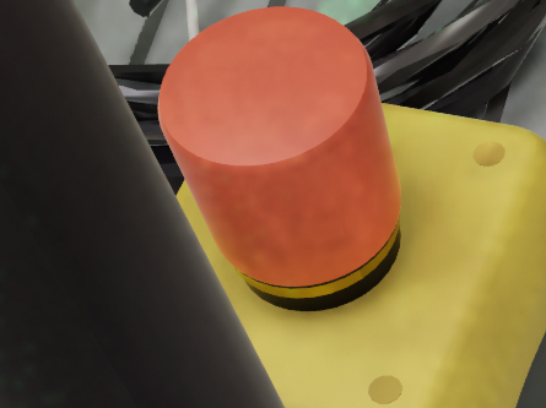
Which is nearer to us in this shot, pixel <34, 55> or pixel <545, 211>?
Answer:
pixel <34, 55>
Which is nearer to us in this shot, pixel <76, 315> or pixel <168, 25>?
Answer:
pixel <76, 315>
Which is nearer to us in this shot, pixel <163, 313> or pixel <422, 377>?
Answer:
pixel <163, 313>
